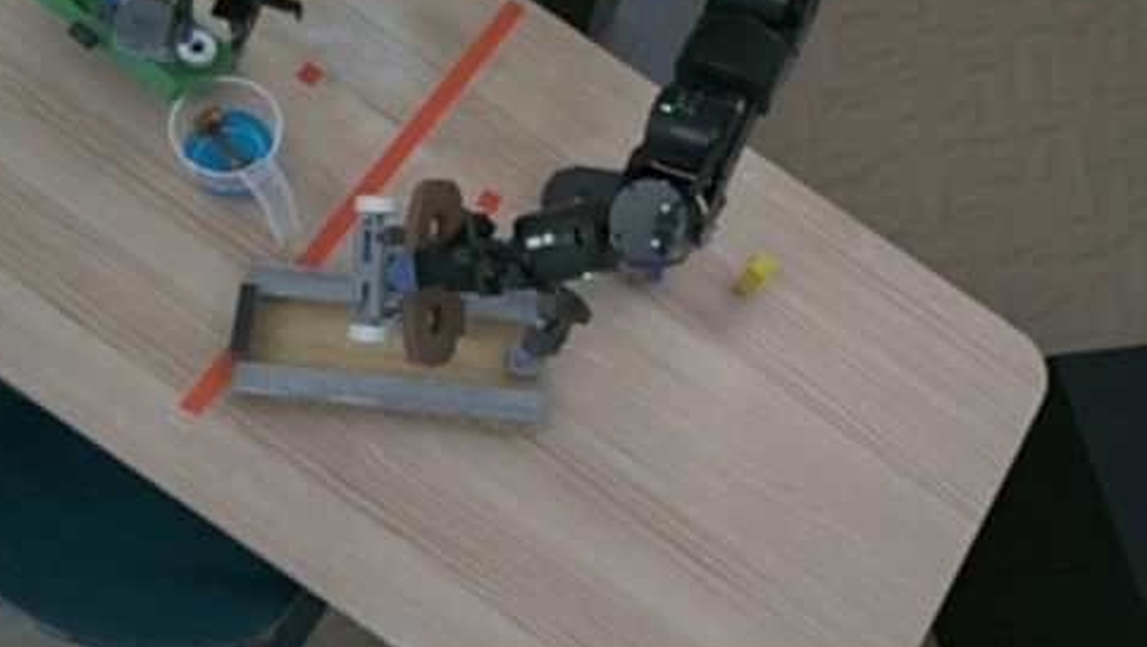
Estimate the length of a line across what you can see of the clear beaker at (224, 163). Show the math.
Actual size ≈ 7.4 cm
Endpoints: (188, 170), (276, 155)
Apparent size = √((276 − 188)² + (170 − 155)²) = 89 px
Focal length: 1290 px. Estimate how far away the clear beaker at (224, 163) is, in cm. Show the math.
Distance from the camera = focal length × actual size / apparent size = 1290 × 7.4 / 89 = 107.3 cm
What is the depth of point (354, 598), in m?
1.077
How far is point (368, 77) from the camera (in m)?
1.226
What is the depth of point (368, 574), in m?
1.085
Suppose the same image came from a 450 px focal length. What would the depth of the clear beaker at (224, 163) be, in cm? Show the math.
Distance from the camera = focal length × actual size / apparent size = 450 × 7.4 / 89 = 37.4 cm
